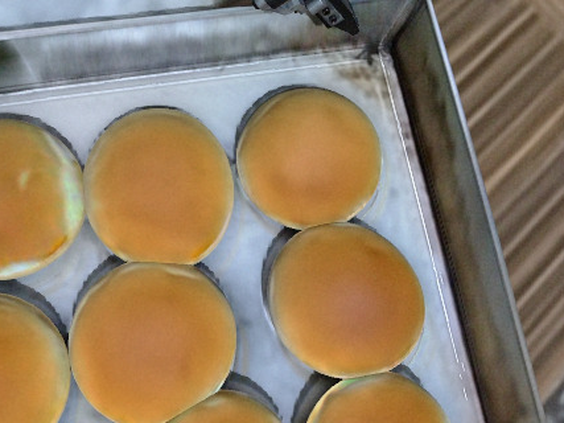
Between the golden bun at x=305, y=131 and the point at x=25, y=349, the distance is 0.227 metres.
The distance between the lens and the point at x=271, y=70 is 0.418 metres.
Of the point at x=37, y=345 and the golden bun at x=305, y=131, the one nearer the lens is the point at x=37, y=345.
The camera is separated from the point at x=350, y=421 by 0.333 metres.
